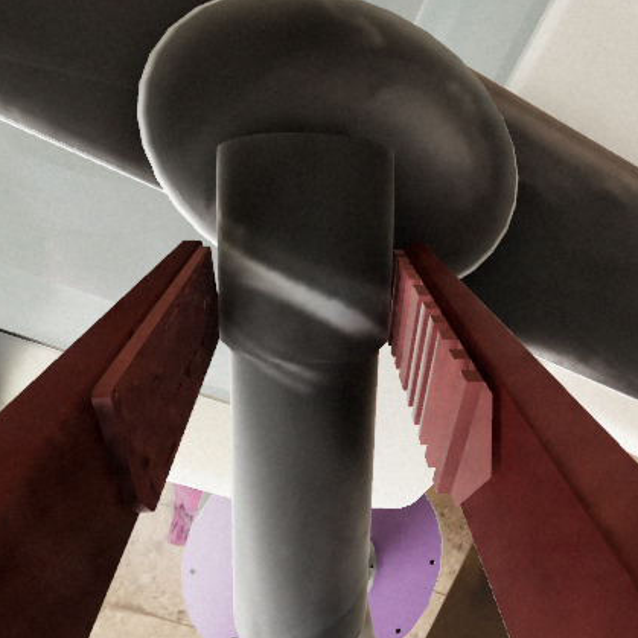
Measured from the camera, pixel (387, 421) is 15 centimetres away.
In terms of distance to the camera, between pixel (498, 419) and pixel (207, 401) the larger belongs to pixel (207, 401).
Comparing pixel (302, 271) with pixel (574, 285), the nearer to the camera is pixel (302, 271).
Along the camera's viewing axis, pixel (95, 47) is 8 centimetres out.
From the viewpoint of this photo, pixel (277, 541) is 8 centimetres away.
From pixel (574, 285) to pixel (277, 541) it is 10 centimetres.
